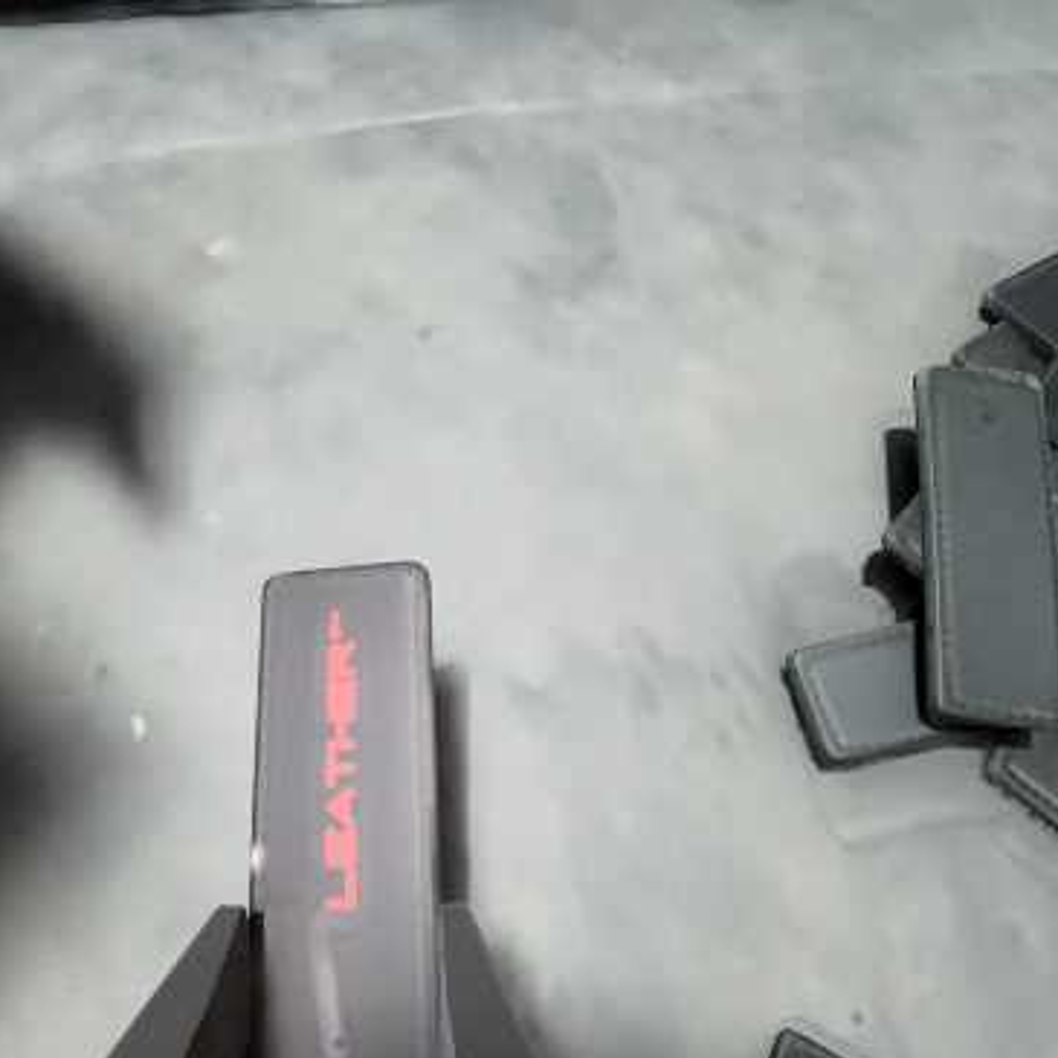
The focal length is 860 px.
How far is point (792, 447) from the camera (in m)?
0.18
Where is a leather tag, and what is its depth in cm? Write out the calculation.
Position in the image: (1013, 589)
Edge pixels: (983, 368), (999, 727)
Apparent size = √((999 - 983)² + (727 - 368)²) = 359 px
Actual size ≈ 6.4 cm
Depth = focal length · actual size / apparent size = 860 · 6.4 / 359 = 15.3 cm
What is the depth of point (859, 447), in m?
0.18
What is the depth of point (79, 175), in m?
0.20
